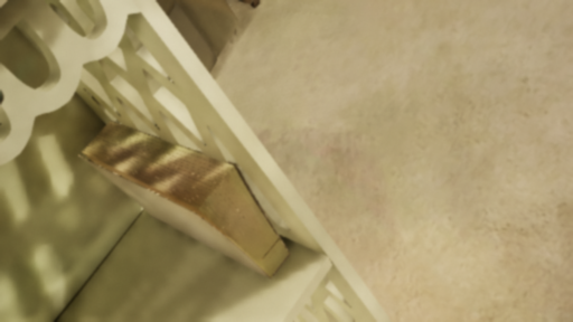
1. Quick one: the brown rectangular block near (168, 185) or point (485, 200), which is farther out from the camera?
Point (485, 200).
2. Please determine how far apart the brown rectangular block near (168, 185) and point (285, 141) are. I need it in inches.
Approximately 54.0 inches.
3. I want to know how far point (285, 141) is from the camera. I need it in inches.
Approximately 76.7 inches.
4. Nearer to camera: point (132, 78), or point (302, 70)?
Point (132, 78).
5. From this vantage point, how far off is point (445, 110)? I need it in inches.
Approximately 69.3 inches.
